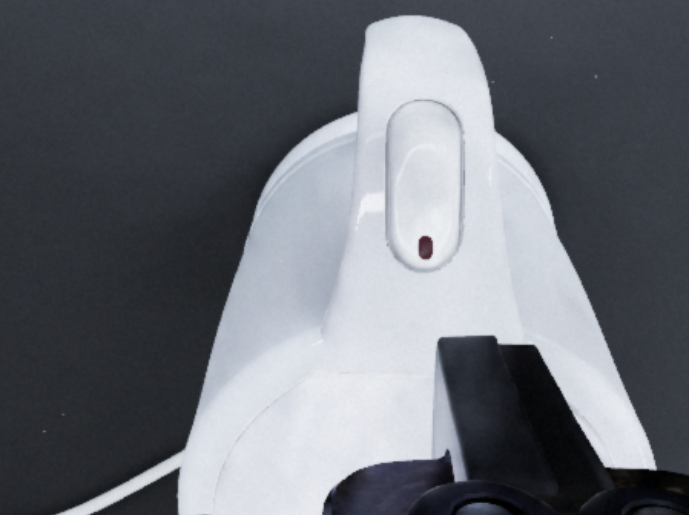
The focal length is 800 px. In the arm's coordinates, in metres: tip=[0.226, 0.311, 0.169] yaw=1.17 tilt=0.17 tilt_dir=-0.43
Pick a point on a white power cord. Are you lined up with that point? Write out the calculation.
White power cord: at (160, 469)
Spot straight below the gripper: (437, 194)
Error right in the picture: about -0.124 m
Error up in the picture: about -0.211 m
Picture right, in the arm's axes = (cos(yaw), sin(yaw)) = (cos(1.17), sin(1.17)) = (0.390, 0.921)
Picture up, in the arm's axes = (-sin(yaw), cos(yaw)) = (-0.921, 0.390)
Move = error right * picture right + error up * picture up = -0.124 * (0.390, 0.921) + (-0.211) * (-0.921, 0.390) = (0.146, -0.196) m
Goal = tip + move = (0.226, 0.311) + (0.146, -0.196) = (0.372, 0.115) m
Length of the move = sqrt(0.146^2 + (-0.196)^2) = 0.244 m
Lined up (within 0.02 m)? 0.244 >= 0.02, so no
